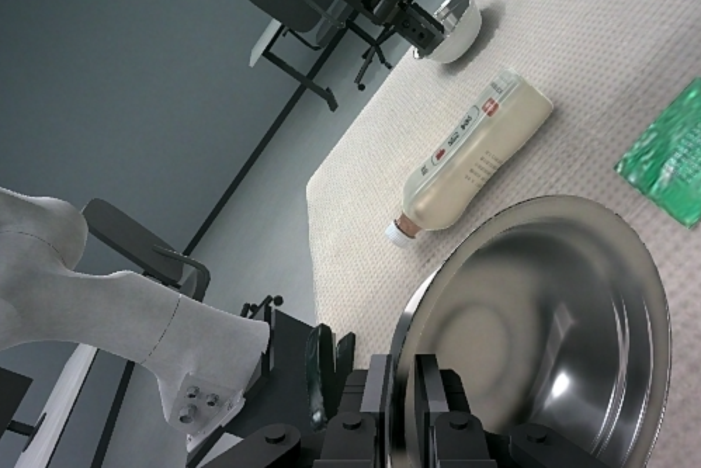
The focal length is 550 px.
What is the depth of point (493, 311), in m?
0.23
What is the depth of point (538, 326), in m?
0.24
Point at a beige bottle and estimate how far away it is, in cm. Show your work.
Pixel: (521, 101)
Edge pixels: (445, 139), (489, 178)
Apparent span = √((489 − 445)² + (178 − 139)²) = 59 px
Real span ≈ 6.1 cm
Distance from the camera = focal length × real span / apparent span = 550 × 6.1 / 59 = 56.9 cm
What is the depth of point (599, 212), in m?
0.20
